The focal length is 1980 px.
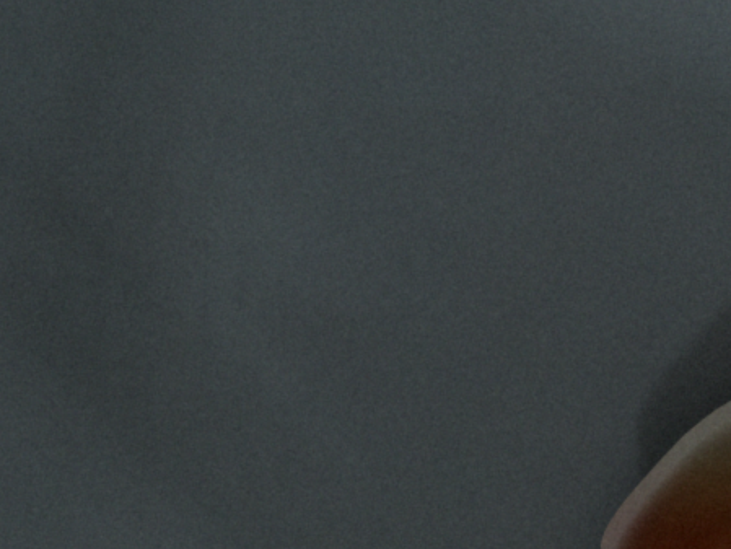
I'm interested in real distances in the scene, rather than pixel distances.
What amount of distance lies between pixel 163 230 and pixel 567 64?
5.0cm

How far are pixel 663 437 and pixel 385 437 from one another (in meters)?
0.032

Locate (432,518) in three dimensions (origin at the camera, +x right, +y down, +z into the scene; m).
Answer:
(0.008, 0.028, 0.228)

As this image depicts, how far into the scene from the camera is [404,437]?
22.8 centimetres

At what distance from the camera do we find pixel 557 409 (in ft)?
0.749

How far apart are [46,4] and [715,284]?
0.083m

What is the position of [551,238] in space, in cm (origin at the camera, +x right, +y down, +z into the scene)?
(2.1, -0.4, 22.8)

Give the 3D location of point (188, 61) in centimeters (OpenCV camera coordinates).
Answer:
(-2.0, -2.4, 22.9)

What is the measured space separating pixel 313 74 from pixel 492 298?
0.108 ft

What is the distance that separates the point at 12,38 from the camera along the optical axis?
22.9 cm

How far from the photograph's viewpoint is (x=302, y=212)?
0.750 ft

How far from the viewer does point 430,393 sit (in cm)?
22.8

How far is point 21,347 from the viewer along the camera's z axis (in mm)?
229

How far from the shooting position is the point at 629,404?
22.8cm

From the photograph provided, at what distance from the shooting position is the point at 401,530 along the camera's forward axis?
0.750ft

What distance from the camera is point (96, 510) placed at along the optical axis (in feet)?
0.751
